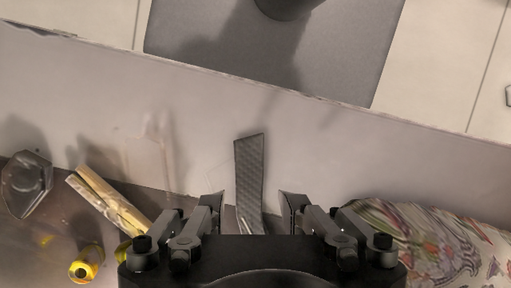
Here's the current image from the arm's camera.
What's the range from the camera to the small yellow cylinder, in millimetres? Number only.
246
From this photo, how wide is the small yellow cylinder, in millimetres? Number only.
16
